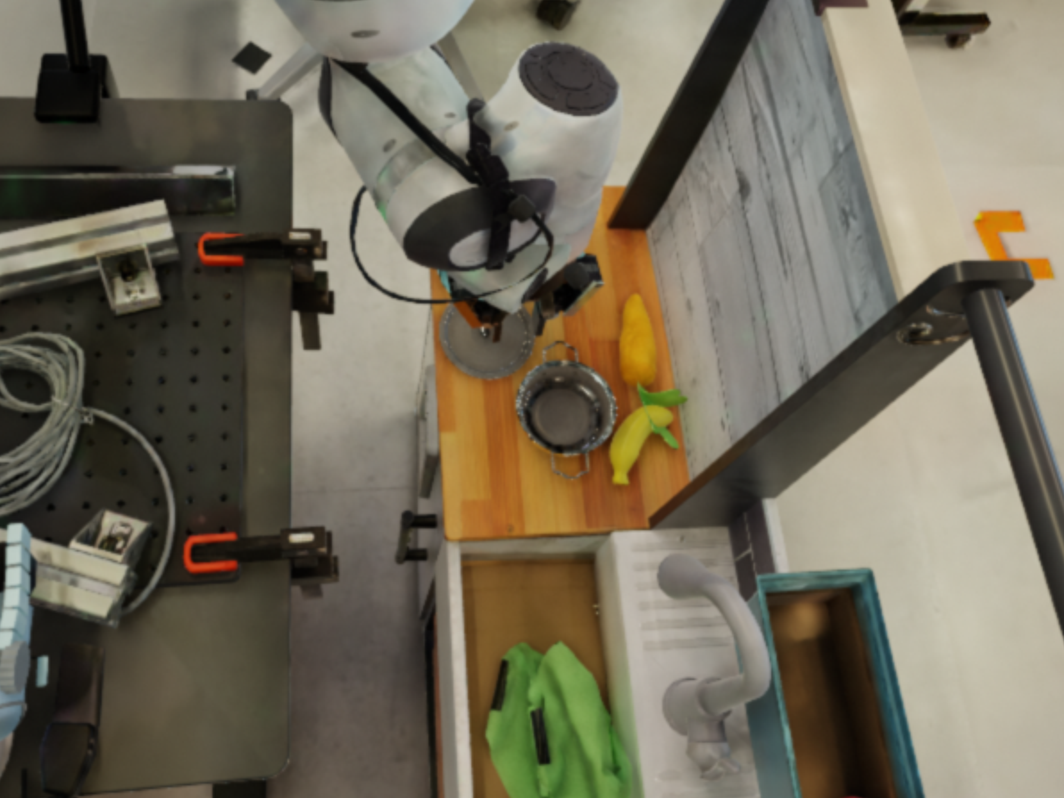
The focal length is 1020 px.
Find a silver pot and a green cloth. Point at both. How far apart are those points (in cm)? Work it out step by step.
Silver pot: at (582, 416), depth ≈ 102.5 cm
Green cloth: at (561, 732), depth ≈ 95.5 cm
Gap across the image ≈ 29.2 cm
Depth gap = 102.5 - 95.5 = 7.0 cm
Total distance = sqrt(gap across the image^2 + depth gap^2) = sqrt(29.2^2 + 7.0^2) = 30.0 cm
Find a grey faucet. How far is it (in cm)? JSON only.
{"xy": [693, 579], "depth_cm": 79.1}
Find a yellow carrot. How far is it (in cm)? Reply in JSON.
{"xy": [643, 365], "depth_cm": 101.8}
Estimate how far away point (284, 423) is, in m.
0.842
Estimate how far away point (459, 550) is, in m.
0.964
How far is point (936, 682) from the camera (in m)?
1.540
